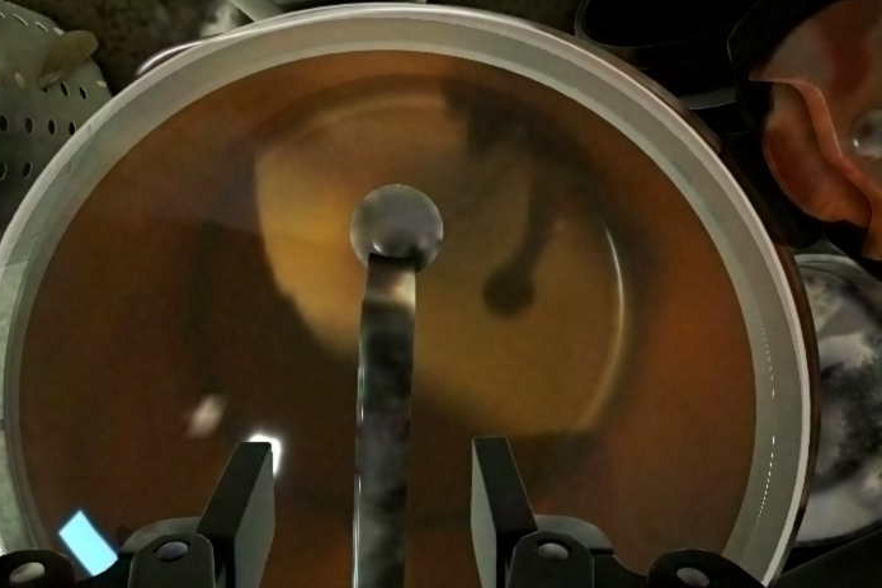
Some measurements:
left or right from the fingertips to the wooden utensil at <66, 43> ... Left.
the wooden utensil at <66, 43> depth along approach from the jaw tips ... 0.142 meters.
